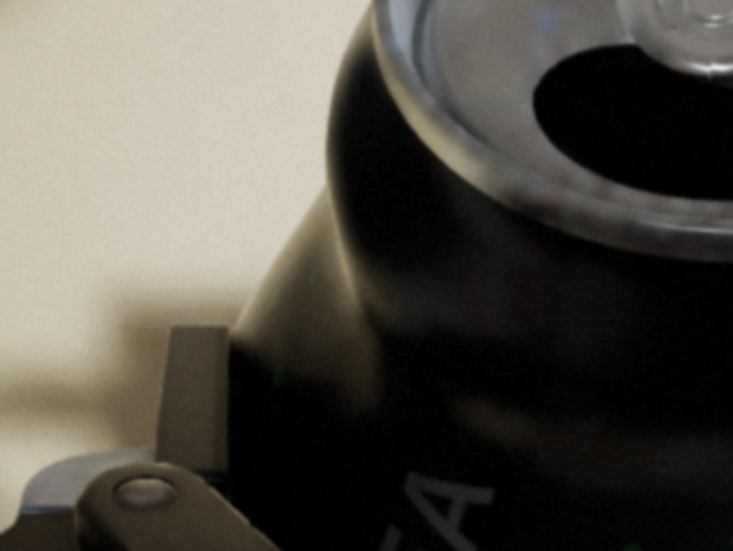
The camera is separated from the spot at pixel (50, 78) by 11 in.
The segment joining the spot at pixel (50, 78) and the spot at pixel (532, 48) has a length of 7 in.
From the lens, the spot at pixel (112, 72) is about 11 in away.
